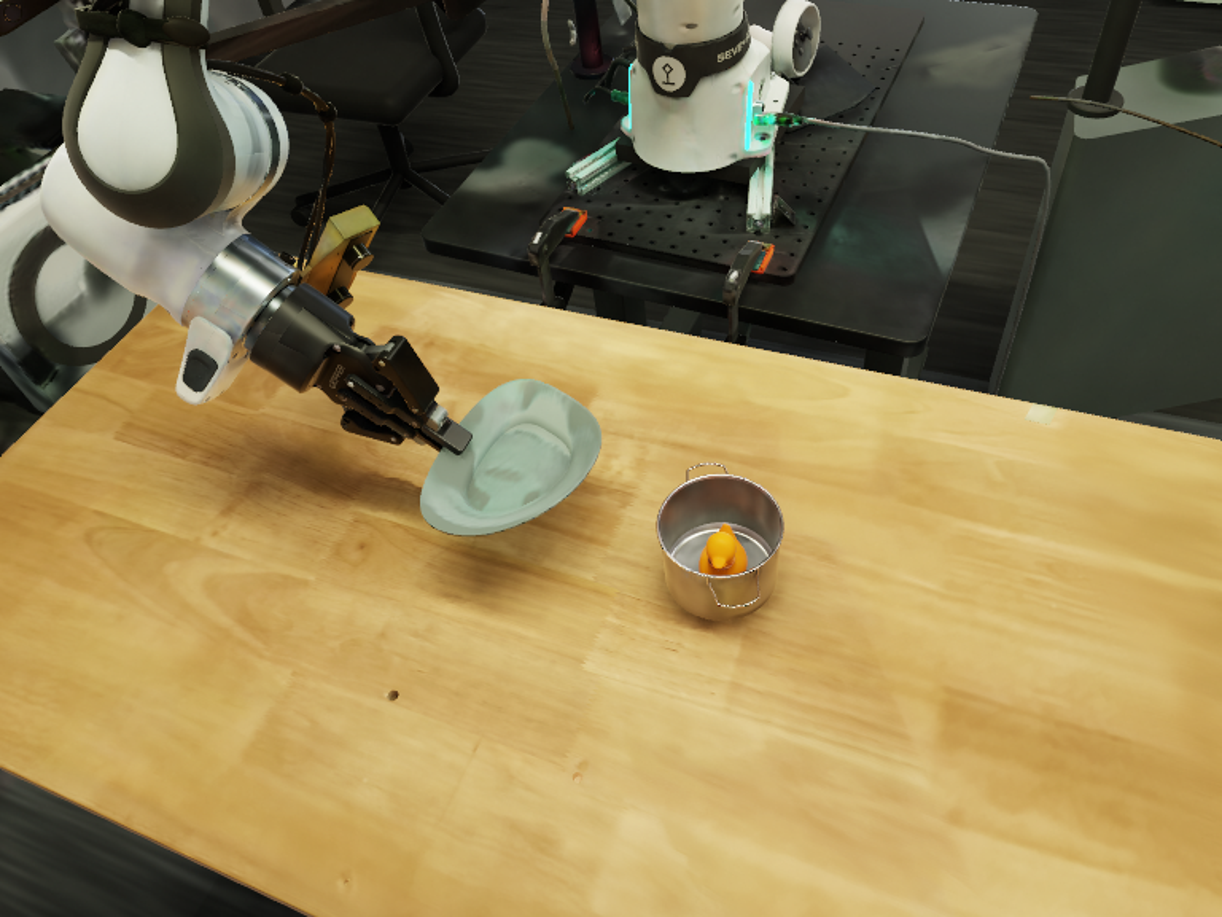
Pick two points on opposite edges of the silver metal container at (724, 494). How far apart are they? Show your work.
Physical size ≈ 11.5 cm
Edges: (706, 619), (727, 472)
Apparent size = √((727 - 706)² + (619 - 472)²) = 148 px
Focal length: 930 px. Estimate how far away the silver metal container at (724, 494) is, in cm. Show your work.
Distance = focal length · physical size / apparent size = 930 · 11.5 / 148 = 72.3 cm
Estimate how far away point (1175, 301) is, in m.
1.527
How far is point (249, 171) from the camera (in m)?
0.637
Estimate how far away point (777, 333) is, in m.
1.984
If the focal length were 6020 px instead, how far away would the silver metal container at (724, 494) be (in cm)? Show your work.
Distance = focal length · physical size / apparent size = 6020 · 11.5 / 148 = 467.8 cm
